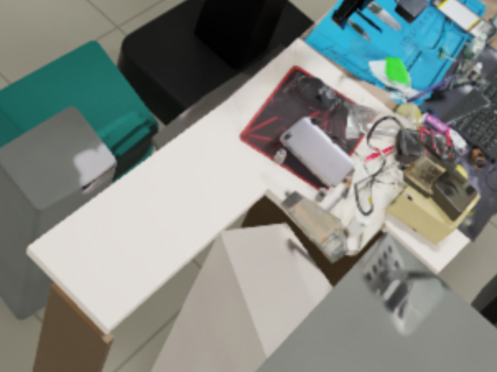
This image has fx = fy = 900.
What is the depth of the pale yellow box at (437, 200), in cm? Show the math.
True size ≈ 14.6 cm
Opposite edges: (403, 174), (462, 220)
Size in the image = √((462 − 403)² + (220 − 174)²) = 75 px
Depth = focal length × true size / size in the image = 900 × 14.6 / 75 = 175.2 cm
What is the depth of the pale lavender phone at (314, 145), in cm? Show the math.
True size ≈ 14.5 cm
Opposite edges: (294, 125), (345, 176)
Size in the image = √((345 − 294)² + (176 − 125)²) = 72 px
Depth = focal length × true size / size in the image = 900 × 14.5 / 72 = 181.2 cm
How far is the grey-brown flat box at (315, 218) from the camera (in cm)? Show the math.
True size ≈ 15.5 cm
Opposite edges: (292, 192), (346, 253)
Size in the image = √((346 − 292)² + (253 − 192)²) = 81 px
Depth = focal length × true size / size in the image = 900 × 15.5 / 81 = 172.2 cm
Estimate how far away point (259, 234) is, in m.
1.690
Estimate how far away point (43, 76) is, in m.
2.280
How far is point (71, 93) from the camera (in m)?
2.274
